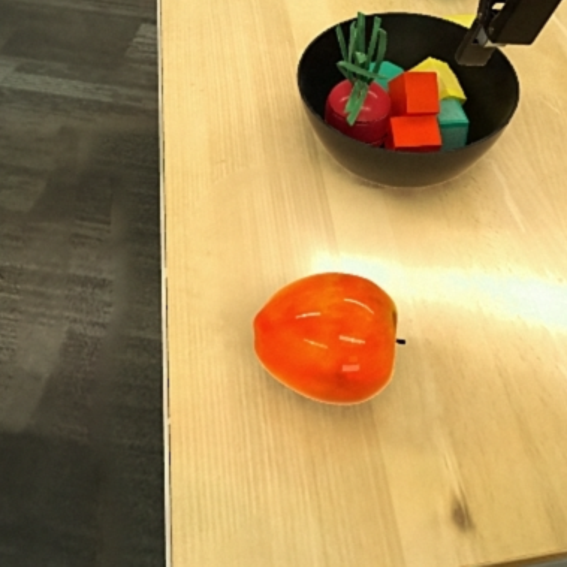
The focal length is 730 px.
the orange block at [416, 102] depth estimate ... 55.6cm
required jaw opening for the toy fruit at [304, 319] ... 8.3cm
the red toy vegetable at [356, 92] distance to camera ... 51.9cm
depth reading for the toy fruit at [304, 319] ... 41.0cm
